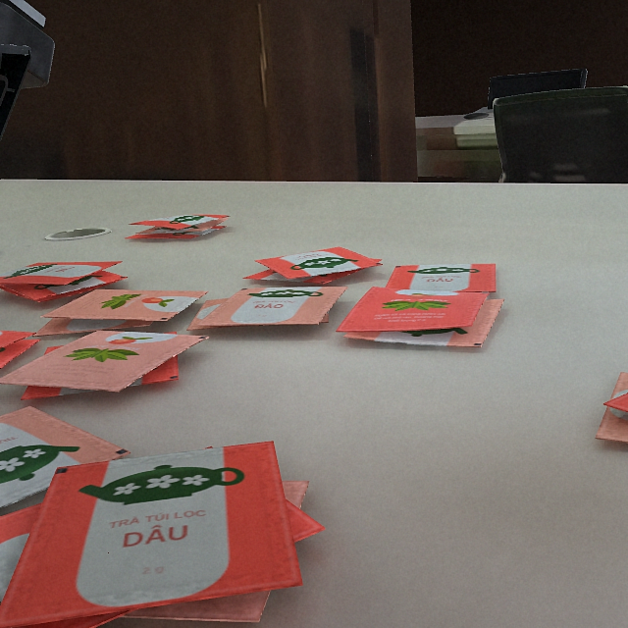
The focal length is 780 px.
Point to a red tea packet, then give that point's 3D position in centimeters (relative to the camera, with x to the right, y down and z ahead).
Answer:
(391, 303), at (4.0, -0.5, 40.0)

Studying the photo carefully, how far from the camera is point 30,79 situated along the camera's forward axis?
0.383 m

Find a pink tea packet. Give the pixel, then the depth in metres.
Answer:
(242, 308), 0.417 metres

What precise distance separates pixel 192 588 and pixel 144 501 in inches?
1.56

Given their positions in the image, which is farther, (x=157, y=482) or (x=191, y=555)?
(x=157, y=482)

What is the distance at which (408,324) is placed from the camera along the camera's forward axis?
14.57 inches

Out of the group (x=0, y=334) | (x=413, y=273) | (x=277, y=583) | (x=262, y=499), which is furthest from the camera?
(x=413, y=273)

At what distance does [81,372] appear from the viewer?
0.332 m

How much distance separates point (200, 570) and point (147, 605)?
0.048 ft

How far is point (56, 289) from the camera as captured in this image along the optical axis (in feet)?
1.668

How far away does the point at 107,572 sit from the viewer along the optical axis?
17.5 centimetres

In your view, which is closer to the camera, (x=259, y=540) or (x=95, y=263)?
(x=259, y=540)

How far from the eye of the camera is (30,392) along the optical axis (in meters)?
0.331

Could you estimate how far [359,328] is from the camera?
1.230 feet

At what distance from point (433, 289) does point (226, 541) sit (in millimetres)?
288

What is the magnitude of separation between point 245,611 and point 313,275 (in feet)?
1.073

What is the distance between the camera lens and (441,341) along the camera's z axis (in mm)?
358

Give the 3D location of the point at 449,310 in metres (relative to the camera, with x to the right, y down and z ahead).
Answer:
(0.066, -0.002, 0.380)

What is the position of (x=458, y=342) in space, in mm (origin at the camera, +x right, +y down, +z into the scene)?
(66, 13, 355)
